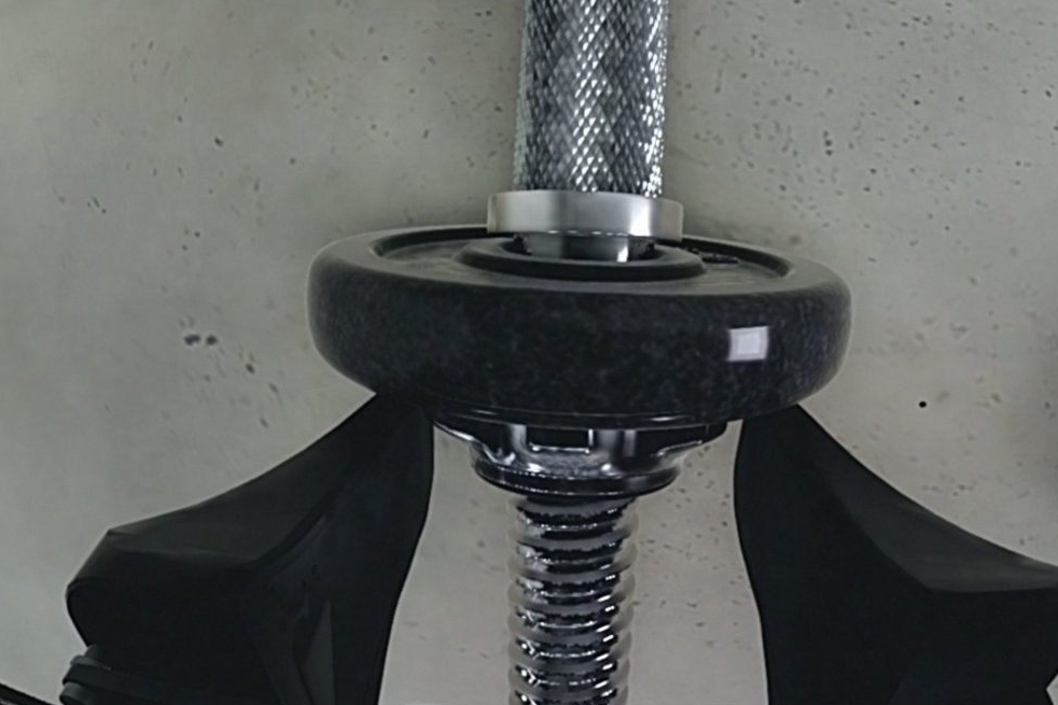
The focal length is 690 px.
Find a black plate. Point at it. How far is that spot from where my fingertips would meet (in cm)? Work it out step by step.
Where the fingertips would meet: at (587, 427), depth ≈ 12.4 cm
Black plate: at (450, 351), depth ≈ 7.7 cm
Ahead = object depth - fingertip depth = 7.7 - 12.4 = -4.7 cm
Right of the fingertips ≈ -1.4 cm
Down from the fingertips ≈ -1.5 cm
Total distance = √(ahead² + right² + down²) = √((-4.7)² + (-1.4)² + (-1.5)²) = 5.1 cm
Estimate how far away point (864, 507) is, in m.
0.08
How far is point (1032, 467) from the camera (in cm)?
16.9
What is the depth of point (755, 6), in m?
0.15
